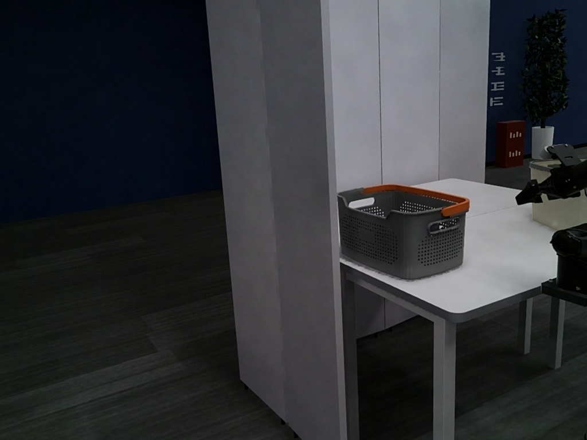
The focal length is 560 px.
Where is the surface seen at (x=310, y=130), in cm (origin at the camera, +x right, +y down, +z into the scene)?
(5.0, -25.3, 158.0)

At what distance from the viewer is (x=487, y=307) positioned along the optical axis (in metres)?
1.348

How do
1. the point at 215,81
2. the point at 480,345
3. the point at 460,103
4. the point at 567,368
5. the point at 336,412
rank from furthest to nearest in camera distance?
the point at 460,103 > the point at 480,345 > the point at 567,368 > the point at 215,81 > the point at 336,412

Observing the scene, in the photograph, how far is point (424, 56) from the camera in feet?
8.745

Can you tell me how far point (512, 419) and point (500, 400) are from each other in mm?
127

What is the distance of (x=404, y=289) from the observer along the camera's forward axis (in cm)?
147.0

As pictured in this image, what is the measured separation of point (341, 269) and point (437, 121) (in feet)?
4.592

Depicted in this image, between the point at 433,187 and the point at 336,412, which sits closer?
the point at 336,412

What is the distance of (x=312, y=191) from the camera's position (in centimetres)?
163.2

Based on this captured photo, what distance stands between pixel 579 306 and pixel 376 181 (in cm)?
138.9

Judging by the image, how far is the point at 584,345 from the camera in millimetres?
2617

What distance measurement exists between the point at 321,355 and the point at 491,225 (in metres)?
0.779

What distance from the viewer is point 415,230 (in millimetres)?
1477

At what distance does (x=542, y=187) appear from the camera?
125.2cm

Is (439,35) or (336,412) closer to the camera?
(336,412)

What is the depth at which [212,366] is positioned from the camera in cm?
262.3

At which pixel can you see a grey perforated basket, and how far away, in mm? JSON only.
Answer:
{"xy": [389, 204], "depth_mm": 1854}

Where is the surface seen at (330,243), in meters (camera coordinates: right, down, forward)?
(0.106, 0.066, 1.594)
